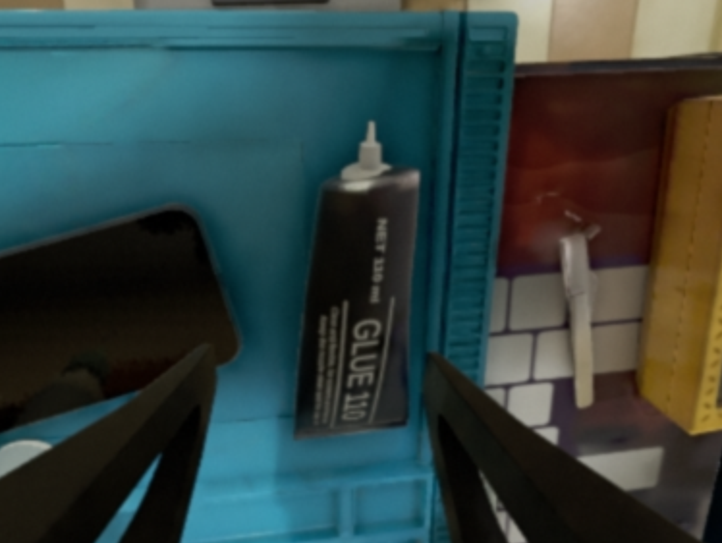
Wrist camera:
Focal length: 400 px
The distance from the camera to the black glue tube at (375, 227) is 14 centimeters.
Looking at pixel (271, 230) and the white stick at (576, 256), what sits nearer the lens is pixel (271, 230).
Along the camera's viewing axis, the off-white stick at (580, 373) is 24 centimeters out.
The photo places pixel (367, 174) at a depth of 14 centimeters.
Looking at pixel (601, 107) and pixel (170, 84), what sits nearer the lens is pixel (170, 84).
